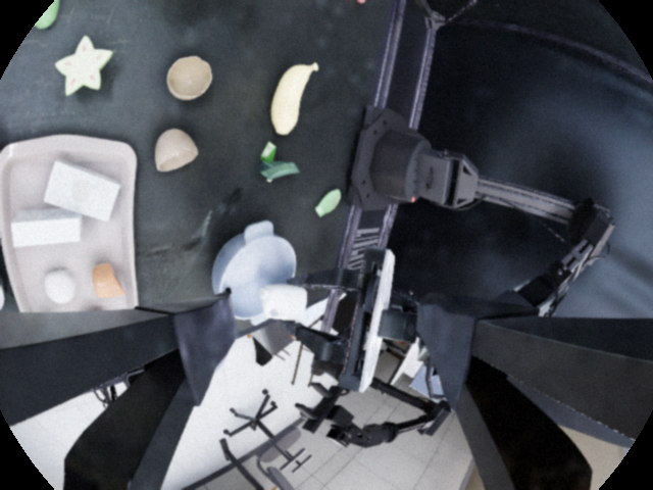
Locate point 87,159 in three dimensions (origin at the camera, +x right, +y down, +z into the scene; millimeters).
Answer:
(-215, -76, 144)

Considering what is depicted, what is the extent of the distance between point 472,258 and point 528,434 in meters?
0.588

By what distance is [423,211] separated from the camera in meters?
0.639

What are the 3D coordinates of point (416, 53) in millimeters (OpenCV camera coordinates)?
(218, -461, 458)

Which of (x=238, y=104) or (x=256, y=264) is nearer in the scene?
(x=238, y=104)

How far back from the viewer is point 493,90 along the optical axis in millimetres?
408

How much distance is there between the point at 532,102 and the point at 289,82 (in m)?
0.510

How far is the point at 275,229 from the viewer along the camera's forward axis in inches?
14.60

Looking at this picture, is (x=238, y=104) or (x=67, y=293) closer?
(x=67, y=293)

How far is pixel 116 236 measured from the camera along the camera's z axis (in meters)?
0.194

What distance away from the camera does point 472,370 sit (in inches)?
1.75

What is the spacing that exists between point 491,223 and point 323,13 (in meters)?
0.555

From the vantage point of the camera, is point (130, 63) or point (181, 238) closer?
point (130, 63)

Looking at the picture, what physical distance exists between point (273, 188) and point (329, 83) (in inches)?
7.15

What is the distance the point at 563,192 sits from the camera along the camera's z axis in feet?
1.277

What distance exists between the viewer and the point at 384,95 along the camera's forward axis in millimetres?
403

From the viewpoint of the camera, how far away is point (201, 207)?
0.266m

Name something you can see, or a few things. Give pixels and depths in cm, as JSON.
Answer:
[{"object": "egg shell", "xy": [172, 150], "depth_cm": 18.0}, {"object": "toy banana", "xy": [283, 123], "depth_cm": 26.2}, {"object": "toy carrot chunk", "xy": [104, 276], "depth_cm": 17.2}]
